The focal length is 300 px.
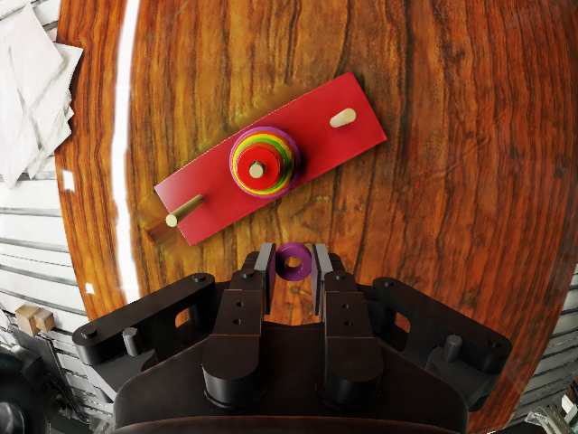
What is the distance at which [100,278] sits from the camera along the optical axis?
263mm

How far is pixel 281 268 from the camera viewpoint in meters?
0.154

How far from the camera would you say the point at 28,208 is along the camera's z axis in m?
0.257

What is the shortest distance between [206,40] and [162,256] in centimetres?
19.1

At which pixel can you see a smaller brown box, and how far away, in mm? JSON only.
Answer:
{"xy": [41, 316], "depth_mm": 266}

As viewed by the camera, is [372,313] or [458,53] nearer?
[372,313]

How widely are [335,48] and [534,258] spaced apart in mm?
299

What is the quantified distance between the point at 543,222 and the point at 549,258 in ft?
0.167

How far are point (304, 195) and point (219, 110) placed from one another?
0.096 metres

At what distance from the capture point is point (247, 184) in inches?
6.75

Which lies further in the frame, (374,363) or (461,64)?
(461,64)

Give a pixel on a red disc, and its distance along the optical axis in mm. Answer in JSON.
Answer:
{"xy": [271, 164], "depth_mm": 168}

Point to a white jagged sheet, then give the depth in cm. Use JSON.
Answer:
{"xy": [63, 128], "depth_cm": 21.6}

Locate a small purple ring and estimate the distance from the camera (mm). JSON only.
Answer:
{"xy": [288, 251], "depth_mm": 152}

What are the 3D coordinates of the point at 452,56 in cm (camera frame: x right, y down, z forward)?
(13.9, -13.6, 20.2)

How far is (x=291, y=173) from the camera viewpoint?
195 millimetres

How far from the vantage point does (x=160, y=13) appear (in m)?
0.196

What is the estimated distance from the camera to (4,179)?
228 mm

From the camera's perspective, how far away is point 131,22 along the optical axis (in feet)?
0.648

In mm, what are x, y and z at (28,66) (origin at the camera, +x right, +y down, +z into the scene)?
(-255, -147, 186)

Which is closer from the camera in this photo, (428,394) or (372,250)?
(428,394)
